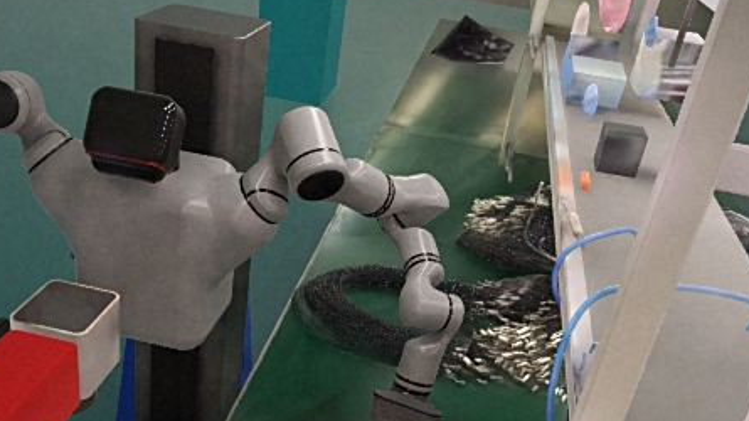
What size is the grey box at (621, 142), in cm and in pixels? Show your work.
Actual size ≈ 9.2 cm
Opposite edges: (613, 175), (627, 124)
Apparent size = sqrt((627 - 613)^2 + (175 - 124)^2) = 53 px
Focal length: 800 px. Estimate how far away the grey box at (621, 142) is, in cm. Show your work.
Distance from the camera = focal length * actual size / apparent size = 800 * 9.2 / 53 = 138.9 cm
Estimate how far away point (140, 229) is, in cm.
111.8
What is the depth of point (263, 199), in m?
1.10
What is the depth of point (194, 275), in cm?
114.3
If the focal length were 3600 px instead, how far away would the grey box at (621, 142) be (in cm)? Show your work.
Distance from the camera = focal length * actual size / apparent size = 3600 * 9.2 / 53 = 624.9 cm
